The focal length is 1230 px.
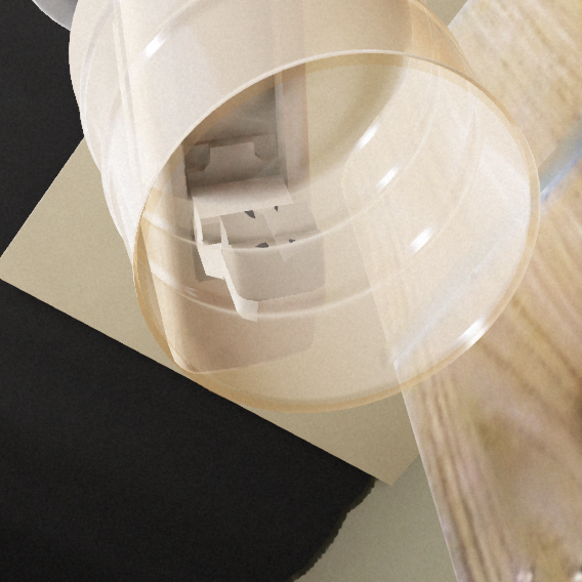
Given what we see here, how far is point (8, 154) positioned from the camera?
1947 mm

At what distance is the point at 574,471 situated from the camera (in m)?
0.410

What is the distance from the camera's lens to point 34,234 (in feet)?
6.469

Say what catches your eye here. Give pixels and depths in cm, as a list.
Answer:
- clear cup [402, 214]: 22.3 cm

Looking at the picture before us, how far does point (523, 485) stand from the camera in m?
0.431

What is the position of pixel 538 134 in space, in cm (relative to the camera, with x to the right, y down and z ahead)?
(11.1, -7.0, 54.7)

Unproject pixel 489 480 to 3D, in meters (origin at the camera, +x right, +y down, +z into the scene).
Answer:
(0.072, 0.069, 0.450)

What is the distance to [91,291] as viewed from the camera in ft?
6.663

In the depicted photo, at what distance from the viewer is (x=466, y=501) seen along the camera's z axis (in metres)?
0.456

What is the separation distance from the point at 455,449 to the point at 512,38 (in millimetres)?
243

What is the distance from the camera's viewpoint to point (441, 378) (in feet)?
1.690

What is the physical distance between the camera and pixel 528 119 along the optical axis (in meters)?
0.562
